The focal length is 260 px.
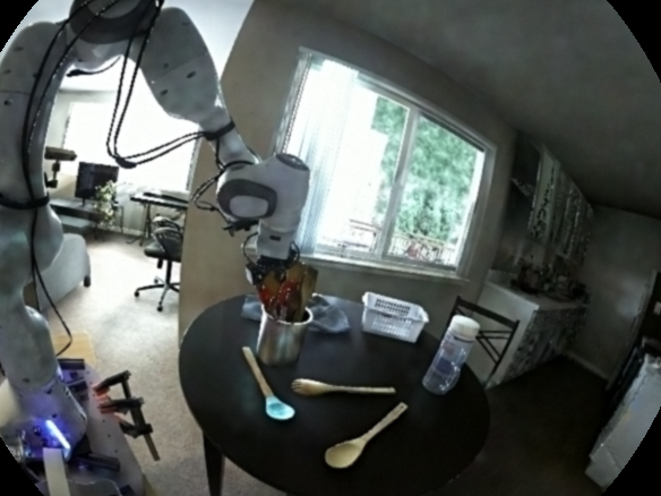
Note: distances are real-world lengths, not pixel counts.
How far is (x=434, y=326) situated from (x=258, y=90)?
7.313ft

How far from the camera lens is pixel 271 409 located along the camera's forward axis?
19.67 inches

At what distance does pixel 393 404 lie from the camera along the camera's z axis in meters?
0.610

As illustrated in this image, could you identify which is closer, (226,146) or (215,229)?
(226,146)

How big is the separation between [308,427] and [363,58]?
6.038ft

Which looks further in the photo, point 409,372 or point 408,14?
point 408,14

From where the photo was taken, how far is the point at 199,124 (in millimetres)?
399

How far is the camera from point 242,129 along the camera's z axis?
1247 mm

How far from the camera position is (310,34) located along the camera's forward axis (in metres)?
1.194

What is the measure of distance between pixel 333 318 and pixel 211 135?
841 millimetres

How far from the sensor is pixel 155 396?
1.056 m

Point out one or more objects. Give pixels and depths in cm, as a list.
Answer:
- turquoise spoon (273, 409): 50.4 cm
- wooden salad fork (320, 387): 61.5 cm
- office chair (160, 248): 187.2 cm
- wooden spoon (351, 452): 42.4 cm
- white plastic basket (417, 326): 99.6 cm
- silver utensil holder (279, 347): 64.9 cm

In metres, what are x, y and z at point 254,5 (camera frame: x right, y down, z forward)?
(-0.451, -1.478, 1.026)

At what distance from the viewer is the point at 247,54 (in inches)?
44.34

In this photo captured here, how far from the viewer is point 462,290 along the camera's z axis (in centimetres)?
210.0

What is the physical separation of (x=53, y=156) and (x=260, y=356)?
90.3 cm

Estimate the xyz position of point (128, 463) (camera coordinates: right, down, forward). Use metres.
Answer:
(-0.349, 0.382, 0.236)
